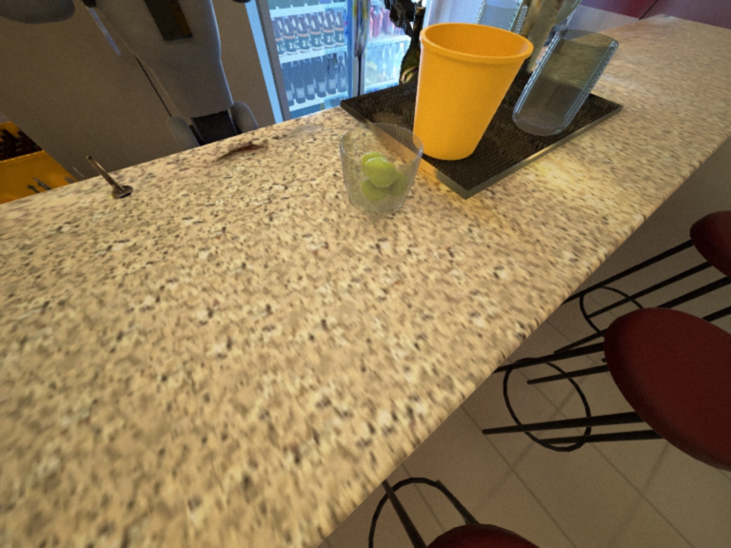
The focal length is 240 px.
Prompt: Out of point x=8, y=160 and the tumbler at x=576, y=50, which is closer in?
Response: tumbler at x=576, y=50

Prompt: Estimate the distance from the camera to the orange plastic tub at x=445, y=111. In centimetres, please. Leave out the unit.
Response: 28.4

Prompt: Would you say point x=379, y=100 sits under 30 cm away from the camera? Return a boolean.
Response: false

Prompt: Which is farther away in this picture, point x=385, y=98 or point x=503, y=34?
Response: point x=385, y=98

